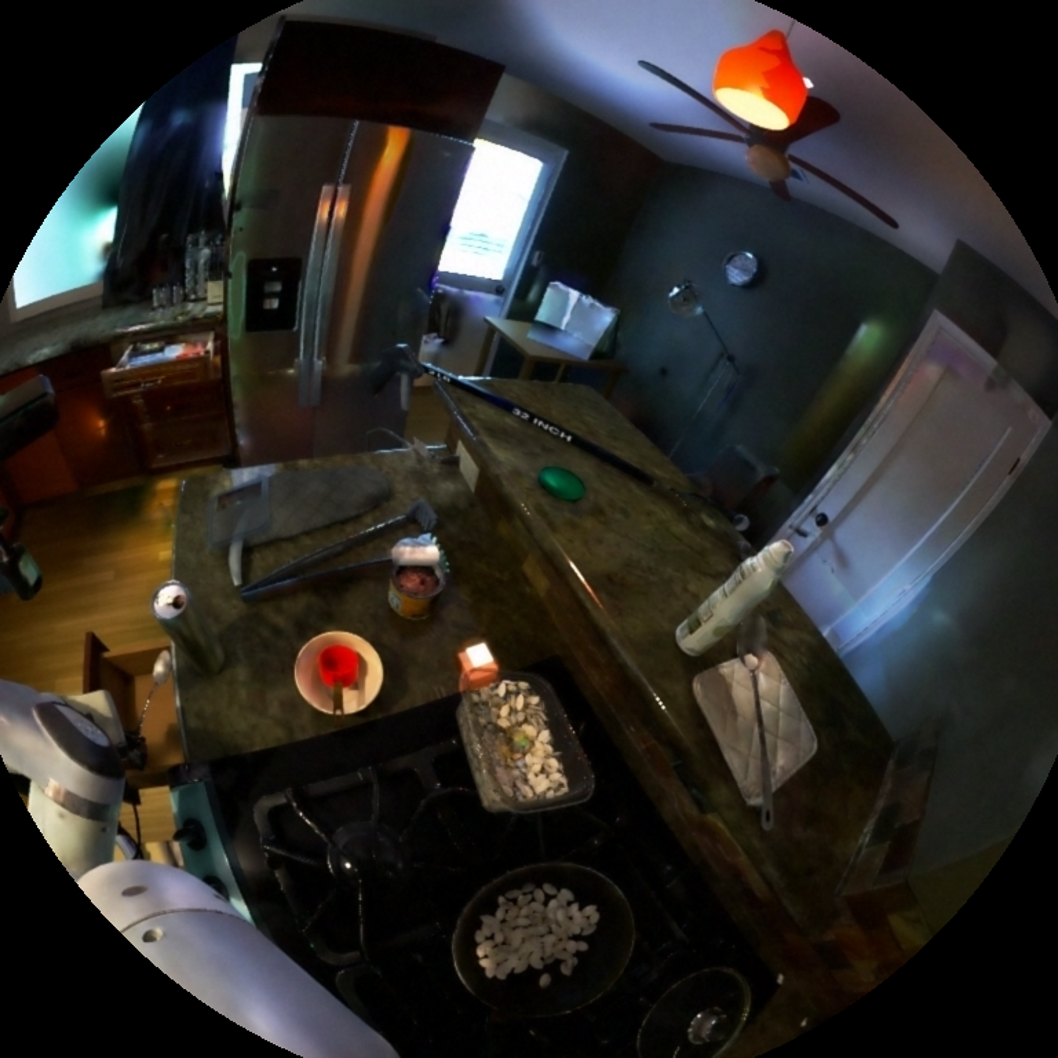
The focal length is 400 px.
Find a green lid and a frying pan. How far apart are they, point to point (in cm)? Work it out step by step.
Green lid: at (572, 491), depth ~ 66.6 cm
Frying pan: at (619, 938), depth ~ 26.6 cm
Gap across the image ~ 52.8 cm
Depth gap = 66.6 - 26.6 = 40.0 cm
Total distance = sqrt(gap across the image**2 + depth gap**2) = sqrt(52.8**2 + 40.0**2) = 66.2 cm
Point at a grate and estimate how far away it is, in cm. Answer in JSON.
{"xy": [474, 864], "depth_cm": 32.9}
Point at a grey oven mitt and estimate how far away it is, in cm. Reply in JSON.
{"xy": [349, 491], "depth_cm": 68.5}
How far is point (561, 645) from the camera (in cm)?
65.1
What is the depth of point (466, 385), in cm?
79.5
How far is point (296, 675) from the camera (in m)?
0.402
